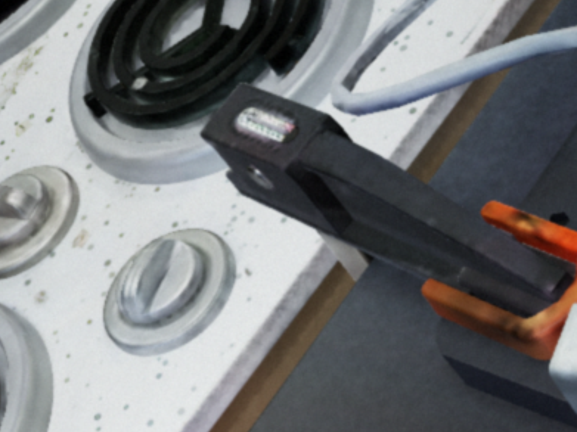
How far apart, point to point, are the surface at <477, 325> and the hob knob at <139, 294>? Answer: 0.291 m
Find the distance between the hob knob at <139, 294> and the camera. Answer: 0.703 m
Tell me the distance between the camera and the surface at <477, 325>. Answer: 0.427 m
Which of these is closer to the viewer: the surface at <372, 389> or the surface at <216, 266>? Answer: the surface at <372, 389>
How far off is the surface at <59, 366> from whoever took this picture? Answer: 0.728 m
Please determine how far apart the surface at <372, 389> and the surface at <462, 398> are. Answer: 0.024 m
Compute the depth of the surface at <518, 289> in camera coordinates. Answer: 0.423 m
